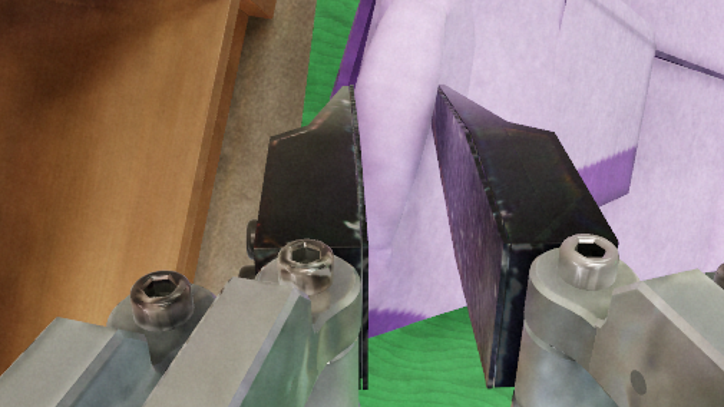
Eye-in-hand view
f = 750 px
The direct distance between the surface at (43, 204) and the surface at (410, 144) works out to 34 centimetres.
Along the camera's viewing axis, the surface at (172, 6) is 39 centimetres out.
The range from the camera to the surface at (43, 204) is 40 centimetres.
Along the camera's viewing axis, the surface at (548, 308) is 7 centimetres out.
The z-distance from the camera to the surface at (142, 284) is 7 centimetres.
From the camera's viewpoint, the closer of the surface at (466, 162) and the surface at (410, 144) is the surface at (466, 162).
Along the camera's viewing axis, the surface at (440, 33) is 13 centimetres out.
The direct distance between the surface at (440, 33) and the surface at (172, 6) works out to 30 centimetres.
